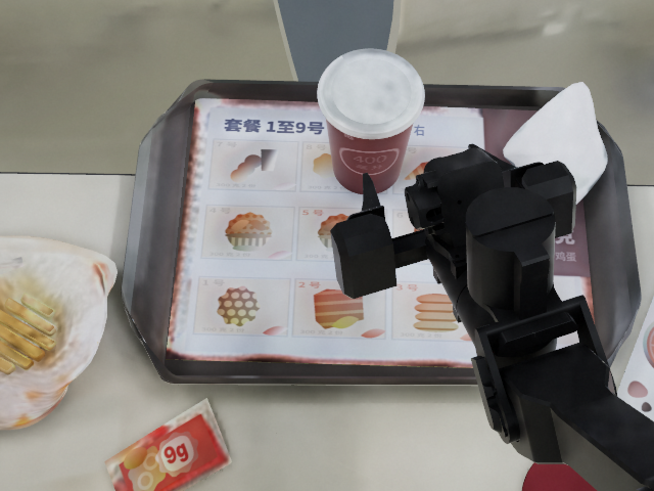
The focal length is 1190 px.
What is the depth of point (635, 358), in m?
1.02
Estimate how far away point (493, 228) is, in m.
0.74
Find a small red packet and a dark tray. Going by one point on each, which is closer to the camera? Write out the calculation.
Small red packet: at (187, 447), depth ≈ 94.0 cm
Dark tray: at (171, 127), depth ≈ 109.8 cm
Compare the depths: 94.0 < 109.8
Answer: small red packet
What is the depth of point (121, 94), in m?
1.40
